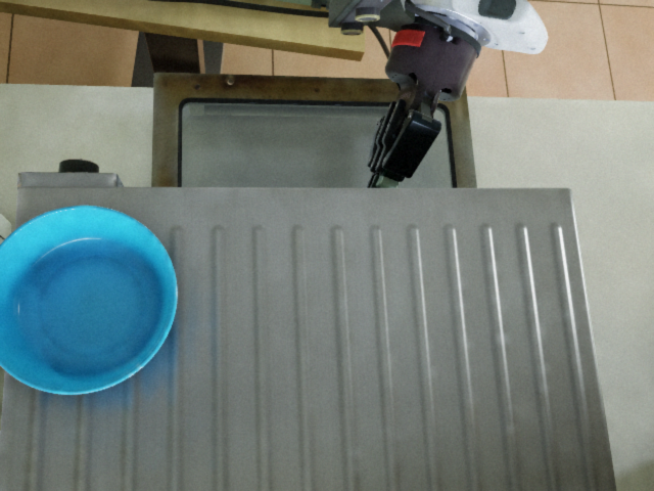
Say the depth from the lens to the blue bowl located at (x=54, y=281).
Around 16.1 inches.

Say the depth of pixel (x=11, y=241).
Around 15.0 inches.

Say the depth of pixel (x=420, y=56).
Around 21.0 inches.

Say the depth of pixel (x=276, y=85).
Around 26.6 inches.

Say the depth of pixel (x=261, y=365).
Around 16.6 inches.

